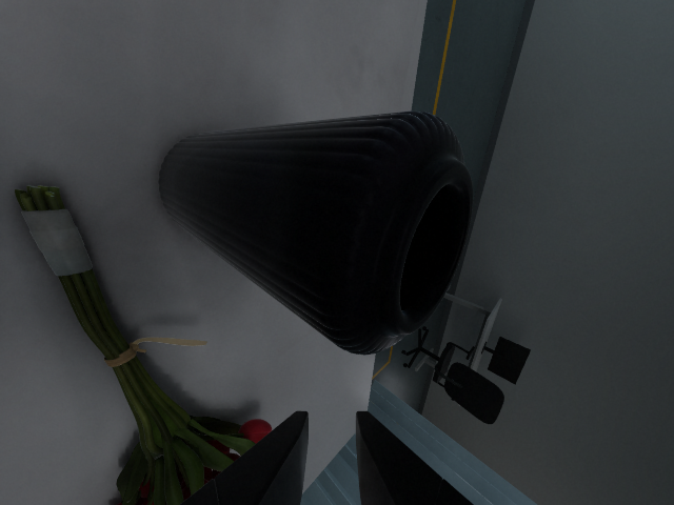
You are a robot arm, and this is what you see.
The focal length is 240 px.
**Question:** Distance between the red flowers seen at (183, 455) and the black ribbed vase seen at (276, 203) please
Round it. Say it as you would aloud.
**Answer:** Ten inches

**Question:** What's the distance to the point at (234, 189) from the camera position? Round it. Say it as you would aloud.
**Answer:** Four inches

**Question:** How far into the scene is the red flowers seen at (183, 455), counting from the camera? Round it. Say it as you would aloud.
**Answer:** Eight inches

